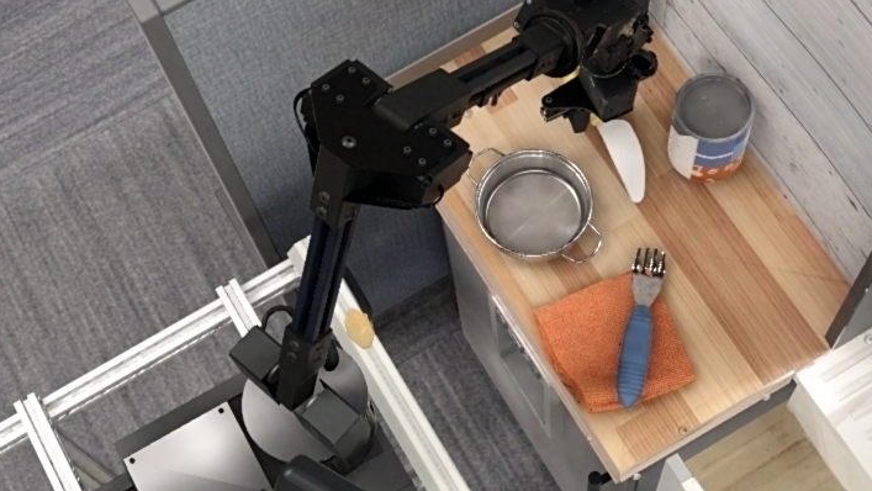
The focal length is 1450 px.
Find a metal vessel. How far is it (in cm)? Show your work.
Position in the image: (535, 196)
Edges: (474, 205), (592, 205)
Size in the image = 592 - 474 = 118 px
True size ≈ 9.7 cm
Distance from the camera = focal length · true size / size in the image = 1450 · 9.7 / 118 = 119.2 cm
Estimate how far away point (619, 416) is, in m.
1.159
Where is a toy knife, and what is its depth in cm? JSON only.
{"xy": [625, 153], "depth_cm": 120.9}
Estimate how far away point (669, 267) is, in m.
1.200
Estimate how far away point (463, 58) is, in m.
1.293
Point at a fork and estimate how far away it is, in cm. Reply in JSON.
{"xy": [637, 349], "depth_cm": 115.5}
